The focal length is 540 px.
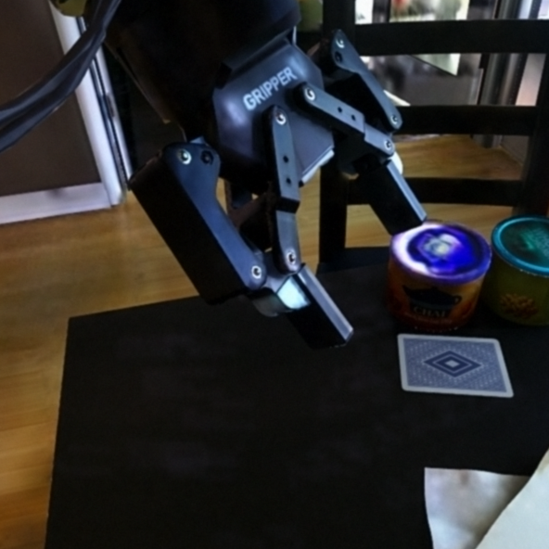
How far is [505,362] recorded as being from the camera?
1.509 feet

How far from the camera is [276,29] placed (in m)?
0.201

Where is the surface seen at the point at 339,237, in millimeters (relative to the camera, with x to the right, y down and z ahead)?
(124, -69, 1022)

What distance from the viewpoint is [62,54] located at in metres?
1.726

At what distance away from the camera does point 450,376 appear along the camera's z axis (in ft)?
1.471

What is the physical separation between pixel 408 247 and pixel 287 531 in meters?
0.258

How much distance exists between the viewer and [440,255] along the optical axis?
18.56 inches

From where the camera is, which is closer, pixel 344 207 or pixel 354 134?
pixel 354 134

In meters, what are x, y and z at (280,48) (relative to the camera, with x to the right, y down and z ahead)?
(0.003, -0.097, 0.234)

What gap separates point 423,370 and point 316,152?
0.278m

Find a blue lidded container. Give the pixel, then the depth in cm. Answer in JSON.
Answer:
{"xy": [440, 248], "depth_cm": 47.8}

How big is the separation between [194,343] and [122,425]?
9.7cm

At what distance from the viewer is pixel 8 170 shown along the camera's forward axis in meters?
1.928

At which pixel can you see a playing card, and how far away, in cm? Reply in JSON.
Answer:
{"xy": [441, 368], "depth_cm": 45.5}

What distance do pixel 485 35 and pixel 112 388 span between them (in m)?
0.769

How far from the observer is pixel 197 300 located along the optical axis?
53.2cm

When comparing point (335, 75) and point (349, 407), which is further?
point (349, 407)

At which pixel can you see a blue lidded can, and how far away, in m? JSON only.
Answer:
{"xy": [417, 304], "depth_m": 0.476}

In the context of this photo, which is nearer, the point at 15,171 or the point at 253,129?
the point at 253,129

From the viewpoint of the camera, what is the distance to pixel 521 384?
44.2cm
